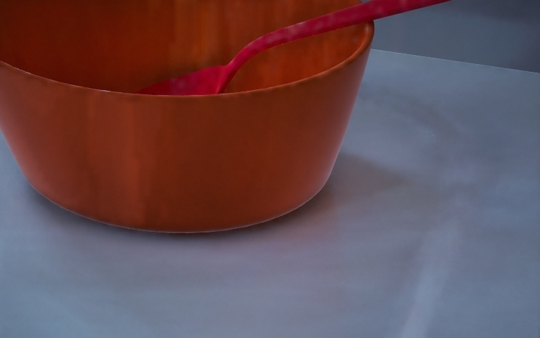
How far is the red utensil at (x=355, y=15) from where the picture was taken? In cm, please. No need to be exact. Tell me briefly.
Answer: Looking through the camera, the red utensil at (x=355, y=15) is about 54 centimetres away.
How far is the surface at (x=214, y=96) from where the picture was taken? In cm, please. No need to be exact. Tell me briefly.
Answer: Looking through the camera, the surface at (x=214, y=96) is about 49 centimetres away.
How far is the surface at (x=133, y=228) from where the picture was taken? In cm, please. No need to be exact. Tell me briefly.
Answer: Looking through the camera, the surface at (x=133, y=228) is about 53 centimetres away.
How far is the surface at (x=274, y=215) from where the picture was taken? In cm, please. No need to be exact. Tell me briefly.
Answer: Looking through the camera, the surface at (x=274, y=215) is about 54 centimetres away.
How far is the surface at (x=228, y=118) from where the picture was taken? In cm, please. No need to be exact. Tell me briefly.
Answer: Looking through the camera, the surface at (x=228, y=118) is about 50 centimetres away.
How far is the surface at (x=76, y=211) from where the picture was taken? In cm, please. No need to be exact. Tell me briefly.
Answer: Looking through the camera, the surface at (x=76, y=211) is about 53 centimetres away.
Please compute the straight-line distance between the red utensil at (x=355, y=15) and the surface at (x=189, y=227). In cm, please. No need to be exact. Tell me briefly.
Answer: Going straight from the red utensil at (x=355, y=15) to the surface at (x=189, y=227) covers 8 centimetres.
